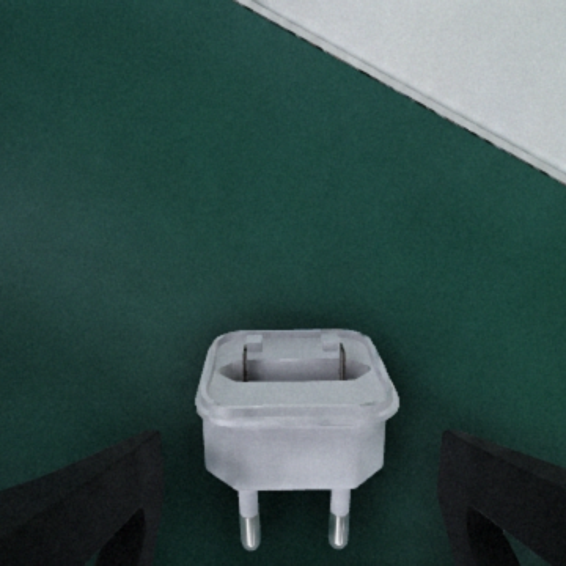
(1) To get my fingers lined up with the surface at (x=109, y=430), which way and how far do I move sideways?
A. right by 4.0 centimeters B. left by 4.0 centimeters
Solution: B
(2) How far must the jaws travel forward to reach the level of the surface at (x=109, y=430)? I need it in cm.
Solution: 1.2 centimeters.
